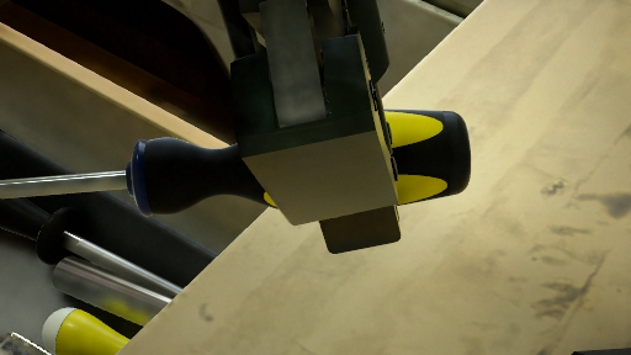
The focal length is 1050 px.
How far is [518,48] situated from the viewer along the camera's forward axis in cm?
46.1

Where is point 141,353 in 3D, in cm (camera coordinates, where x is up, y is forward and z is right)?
(-6.0, 35.7, -5.9)

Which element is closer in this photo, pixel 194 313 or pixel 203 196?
pixel 203 196

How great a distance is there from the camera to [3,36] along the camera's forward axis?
62.8cm

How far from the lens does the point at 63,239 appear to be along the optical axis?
1.987 feet

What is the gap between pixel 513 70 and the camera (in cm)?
45.1

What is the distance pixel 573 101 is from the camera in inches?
17.24

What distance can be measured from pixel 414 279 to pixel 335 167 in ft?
0.560

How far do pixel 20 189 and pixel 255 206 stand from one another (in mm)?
265

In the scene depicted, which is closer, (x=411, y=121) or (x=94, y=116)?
(x=411, y=121)

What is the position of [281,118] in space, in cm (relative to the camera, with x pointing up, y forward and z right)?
(1.1, 19.8, -0.6)

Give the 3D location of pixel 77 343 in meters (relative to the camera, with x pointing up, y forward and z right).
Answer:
(-0.088, 0.556, -0.126)

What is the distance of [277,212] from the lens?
1.308 feet

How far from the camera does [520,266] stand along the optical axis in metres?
0.380

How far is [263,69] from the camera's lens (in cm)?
20.4

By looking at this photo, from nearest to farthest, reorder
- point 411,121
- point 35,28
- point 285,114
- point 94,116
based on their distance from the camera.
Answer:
point 285,114 → point 411,121 → point 94,116 → point 35,28

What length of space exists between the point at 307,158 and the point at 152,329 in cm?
17.6

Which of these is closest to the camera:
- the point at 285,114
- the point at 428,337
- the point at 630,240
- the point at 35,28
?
the point at 285,114

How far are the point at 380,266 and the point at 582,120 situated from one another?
4.48 inches

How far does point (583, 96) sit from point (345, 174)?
247 mm

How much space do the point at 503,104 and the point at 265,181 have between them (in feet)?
0.792

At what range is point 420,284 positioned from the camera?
0.375 m
